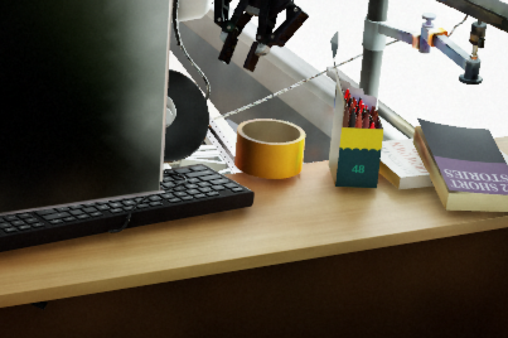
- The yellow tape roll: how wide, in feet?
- 0.3 feet
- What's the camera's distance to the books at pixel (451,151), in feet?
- 11.8 feet
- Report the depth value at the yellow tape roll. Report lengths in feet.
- 11.6 feet
